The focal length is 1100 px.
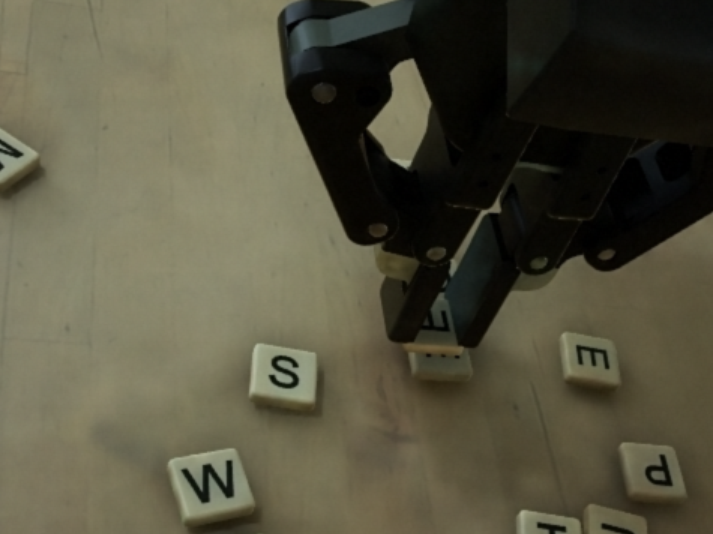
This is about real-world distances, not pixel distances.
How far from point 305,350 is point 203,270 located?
0.134 feet

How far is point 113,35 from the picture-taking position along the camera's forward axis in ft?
1.322

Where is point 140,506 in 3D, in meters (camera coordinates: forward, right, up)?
(0.285, -0.056, -0.062)

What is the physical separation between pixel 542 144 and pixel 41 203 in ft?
0.528

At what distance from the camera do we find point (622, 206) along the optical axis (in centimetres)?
30.7

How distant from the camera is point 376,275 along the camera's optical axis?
360mm

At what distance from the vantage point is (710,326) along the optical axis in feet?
1.272

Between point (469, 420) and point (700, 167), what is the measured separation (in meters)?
0.104

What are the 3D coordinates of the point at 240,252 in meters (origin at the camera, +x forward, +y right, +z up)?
(0.351, -0.036, 0.004)

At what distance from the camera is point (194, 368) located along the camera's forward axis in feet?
1.041

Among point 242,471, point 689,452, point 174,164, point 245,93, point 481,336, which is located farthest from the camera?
point 245,93

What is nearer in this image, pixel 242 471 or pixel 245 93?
pixel 242 471

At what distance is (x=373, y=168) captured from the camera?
284 millimetres

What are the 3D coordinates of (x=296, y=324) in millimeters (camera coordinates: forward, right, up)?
(338, -18, -18)

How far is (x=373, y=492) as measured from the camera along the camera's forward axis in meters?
0.305

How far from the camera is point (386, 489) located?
0.307 meters

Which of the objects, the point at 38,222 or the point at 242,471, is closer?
the point at 242,471

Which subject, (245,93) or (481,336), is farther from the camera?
(245,93)

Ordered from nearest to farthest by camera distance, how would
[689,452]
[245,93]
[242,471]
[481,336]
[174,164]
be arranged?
[242,471], [481,336], [689,452], [174,164], [245,93]

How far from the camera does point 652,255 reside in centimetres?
40.4

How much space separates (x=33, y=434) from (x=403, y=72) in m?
0.214

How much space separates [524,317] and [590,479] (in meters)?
0.063

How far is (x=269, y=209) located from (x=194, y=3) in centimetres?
10.6
